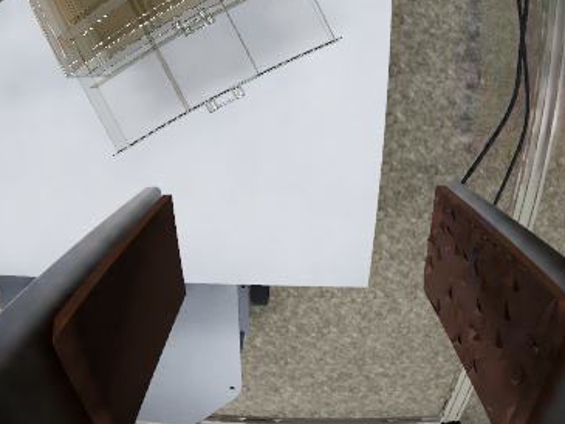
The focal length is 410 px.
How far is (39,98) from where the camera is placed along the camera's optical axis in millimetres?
423

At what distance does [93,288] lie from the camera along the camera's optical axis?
47mm

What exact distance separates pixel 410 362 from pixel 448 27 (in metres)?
1.032

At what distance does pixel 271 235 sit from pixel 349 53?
22.5 cm

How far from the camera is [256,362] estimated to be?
49.19 inches

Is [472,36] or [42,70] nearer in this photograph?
[42,70]

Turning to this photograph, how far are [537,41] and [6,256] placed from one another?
4.206 feet

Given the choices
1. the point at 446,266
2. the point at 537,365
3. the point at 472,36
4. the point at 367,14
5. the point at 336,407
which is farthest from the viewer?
the point at 336,407

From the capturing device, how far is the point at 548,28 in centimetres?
85.8

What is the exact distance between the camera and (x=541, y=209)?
1063 mm

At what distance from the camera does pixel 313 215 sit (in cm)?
46.9

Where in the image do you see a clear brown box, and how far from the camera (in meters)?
(147, 13), 0.305 meters

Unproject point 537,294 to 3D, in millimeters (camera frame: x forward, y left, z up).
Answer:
(43, -31, -9)

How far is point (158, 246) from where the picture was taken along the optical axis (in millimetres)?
73

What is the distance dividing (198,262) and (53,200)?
0.207 m

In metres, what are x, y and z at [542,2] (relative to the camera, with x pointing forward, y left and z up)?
(0.867, -0.700, 0.601)

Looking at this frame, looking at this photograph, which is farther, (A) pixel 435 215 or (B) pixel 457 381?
(B) pixel 457 381

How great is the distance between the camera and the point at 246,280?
1.634 feet
